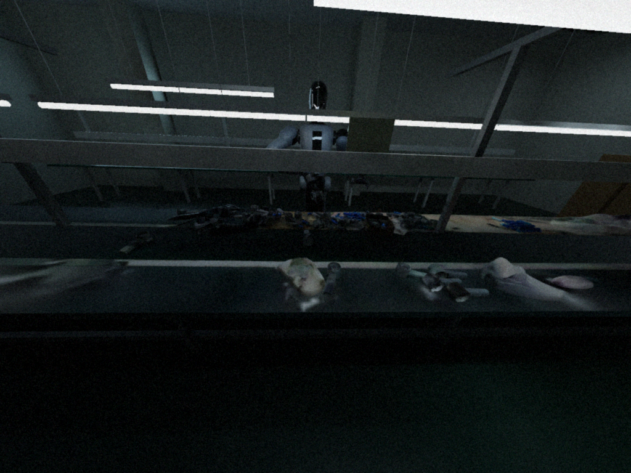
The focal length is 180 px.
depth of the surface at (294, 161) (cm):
94.3
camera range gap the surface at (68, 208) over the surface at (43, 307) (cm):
75.5
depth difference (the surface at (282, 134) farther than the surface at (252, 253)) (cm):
43.8
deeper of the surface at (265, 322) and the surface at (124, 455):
surface at (265, 322)
